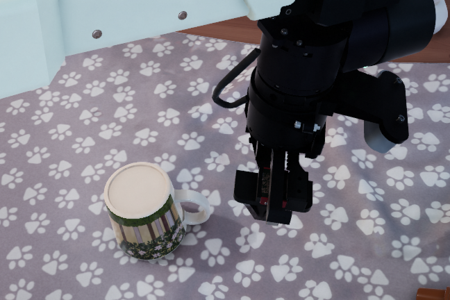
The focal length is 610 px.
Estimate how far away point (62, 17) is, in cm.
30.7
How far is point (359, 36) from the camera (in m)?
0.398
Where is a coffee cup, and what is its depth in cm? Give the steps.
Position in the image: (156, 223)
Opposite edges: (116, 170), (180, 242)
Size in the image = √((180 - 116)² + (242 - 170)²) = 96 px
Real size ≈ 10.5 cm
Distance = focal length × real size / size in the image = 610 × 10.5 / 96 = 66.7 cm
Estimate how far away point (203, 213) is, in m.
0.663
